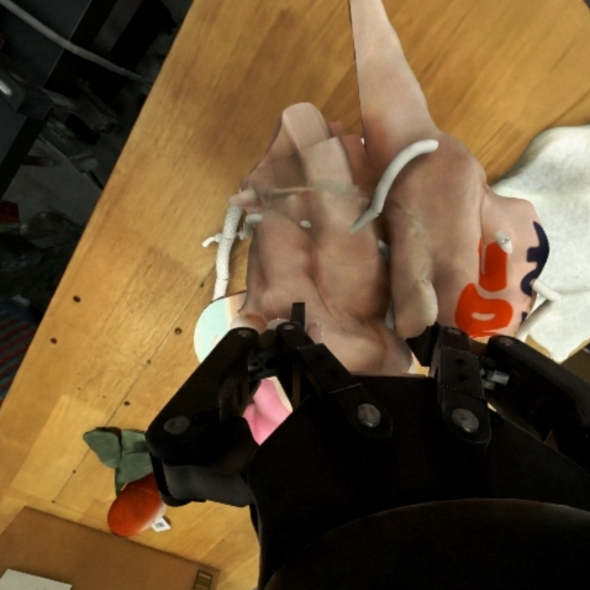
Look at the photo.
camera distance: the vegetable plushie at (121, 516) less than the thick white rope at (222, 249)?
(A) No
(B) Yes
A
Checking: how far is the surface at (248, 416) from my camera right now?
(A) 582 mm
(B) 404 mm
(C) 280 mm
B
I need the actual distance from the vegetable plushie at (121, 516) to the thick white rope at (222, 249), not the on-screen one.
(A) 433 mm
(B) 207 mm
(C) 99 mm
A
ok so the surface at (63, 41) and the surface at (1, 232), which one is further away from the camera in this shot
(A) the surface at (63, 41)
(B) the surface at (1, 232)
B
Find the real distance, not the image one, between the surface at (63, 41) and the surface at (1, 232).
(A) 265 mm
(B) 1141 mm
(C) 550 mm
A
